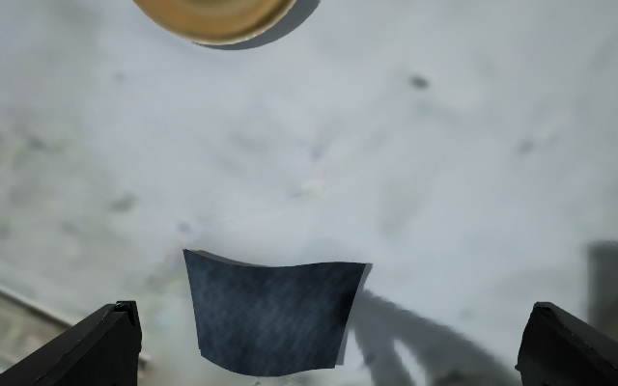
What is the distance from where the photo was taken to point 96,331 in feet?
0.28

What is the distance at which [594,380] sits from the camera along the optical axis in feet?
0.23

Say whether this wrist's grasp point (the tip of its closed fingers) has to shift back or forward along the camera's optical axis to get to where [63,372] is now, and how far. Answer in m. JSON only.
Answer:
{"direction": "back", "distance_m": 0.027}

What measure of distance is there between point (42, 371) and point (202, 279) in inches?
3.89

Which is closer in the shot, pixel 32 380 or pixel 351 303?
pixel 32 380

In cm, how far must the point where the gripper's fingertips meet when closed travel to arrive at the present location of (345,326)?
8.0

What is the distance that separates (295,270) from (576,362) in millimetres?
94

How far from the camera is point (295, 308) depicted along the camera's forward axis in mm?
165

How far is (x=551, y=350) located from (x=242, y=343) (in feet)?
0.35

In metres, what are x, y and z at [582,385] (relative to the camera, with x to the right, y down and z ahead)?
(0.037, 0.026, 0.074)

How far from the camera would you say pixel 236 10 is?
146 mm

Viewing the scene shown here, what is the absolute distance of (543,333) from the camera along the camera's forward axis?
0.09 m

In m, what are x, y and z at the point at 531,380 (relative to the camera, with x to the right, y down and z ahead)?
(0.038, 0.032, 0.091)

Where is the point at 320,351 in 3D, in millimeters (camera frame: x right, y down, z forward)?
(4, 51, 173)

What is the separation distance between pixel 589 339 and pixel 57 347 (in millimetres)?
77

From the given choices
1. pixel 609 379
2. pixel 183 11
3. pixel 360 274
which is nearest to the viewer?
pixel 609 379

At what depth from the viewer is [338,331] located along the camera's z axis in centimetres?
17.4

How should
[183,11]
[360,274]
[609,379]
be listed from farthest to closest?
[360,274]
[183,11]
[609,379]

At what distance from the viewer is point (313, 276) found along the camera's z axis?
16.2 centimetres

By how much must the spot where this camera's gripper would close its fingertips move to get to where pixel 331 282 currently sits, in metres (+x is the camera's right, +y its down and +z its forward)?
(0.004, 0.003, 0.068)

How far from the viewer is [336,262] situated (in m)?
0.16

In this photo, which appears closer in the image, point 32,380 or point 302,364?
point 32,380

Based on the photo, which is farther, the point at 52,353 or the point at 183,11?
the point at 183,11

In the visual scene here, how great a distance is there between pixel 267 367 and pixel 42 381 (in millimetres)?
108

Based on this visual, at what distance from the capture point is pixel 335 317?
0.17 meters

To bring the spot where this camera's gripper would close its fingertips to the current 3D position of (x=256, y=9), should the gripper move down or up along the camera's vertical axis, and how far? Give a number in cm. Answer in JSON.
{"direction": "up", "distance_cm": 7.4}

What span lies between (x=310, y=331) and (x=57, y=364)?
104 millimetres
